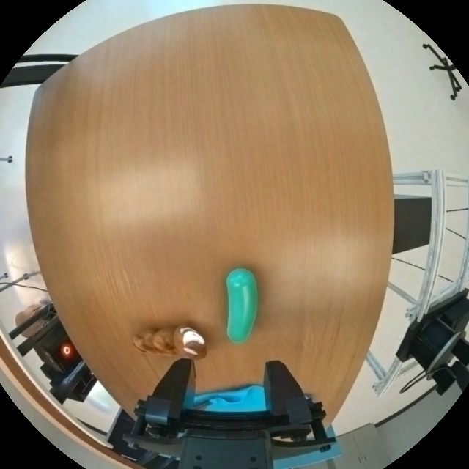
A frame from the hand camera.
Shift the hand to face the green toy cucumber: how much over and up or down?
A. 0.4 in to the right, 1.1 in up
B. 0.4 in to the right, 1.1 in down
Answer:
A
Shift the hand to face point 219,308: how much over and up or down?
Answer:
0.4 in to the left, 0.3 in up
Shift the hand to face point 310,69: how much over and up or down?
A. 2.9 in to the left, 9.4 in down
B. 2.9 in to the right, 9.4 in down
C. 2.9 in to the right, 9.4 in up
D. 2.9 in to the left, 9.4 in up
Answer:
C
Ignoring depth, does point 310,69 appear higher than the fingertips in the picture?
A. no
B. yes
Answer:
B
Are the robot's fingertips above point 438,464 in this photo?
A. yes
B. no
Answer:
A
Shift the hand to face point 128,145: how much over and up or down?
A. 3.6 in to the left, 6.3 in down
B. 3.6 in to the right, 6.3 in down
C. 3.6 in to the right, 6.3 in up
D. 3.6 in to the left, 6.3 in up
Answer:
D
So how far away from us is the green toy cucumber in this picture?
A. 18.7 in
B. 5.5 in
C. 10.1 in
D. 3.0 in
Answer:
B
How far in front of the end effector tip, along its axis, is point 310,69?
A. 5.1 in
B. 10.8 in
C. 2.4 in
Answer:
C
